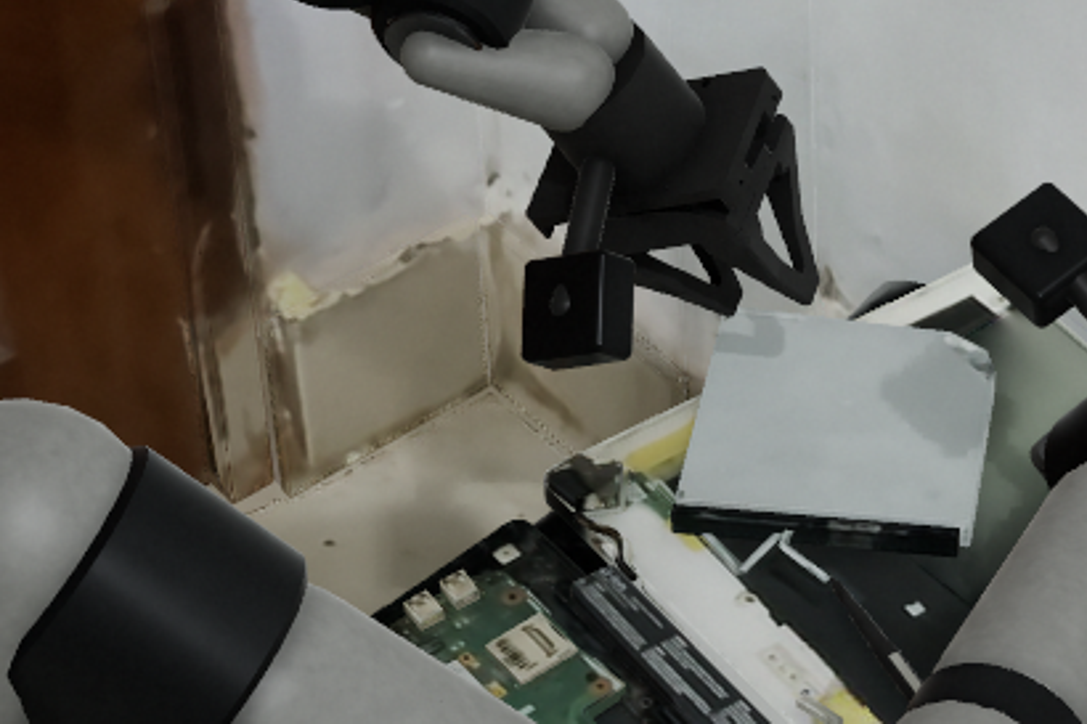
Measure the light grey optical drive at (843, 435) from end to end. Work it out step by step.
Physical span ~ 12.4 cm
Endpoints: (697, 418), (985, 453)
Apparent span = sqrt((985 - 697)**2 + (453 - 418)**2) = 290 px
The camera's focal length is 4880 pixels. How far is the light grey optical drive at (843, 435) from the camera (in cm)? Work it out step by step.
Depth = focal length * physical span / apparent span = 4880 * 12.4 / 290 = 208.7 cm
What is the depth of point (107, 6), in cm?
217.4
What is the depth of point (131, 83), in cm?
220.9
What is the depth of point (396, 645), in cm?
142.2
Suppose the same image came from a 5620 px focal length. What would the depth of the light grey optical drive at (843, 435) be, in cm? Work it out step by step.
Depth = focal length * physical span / apparent span = 5620 * 12.4 / 290 = 240.3 cm
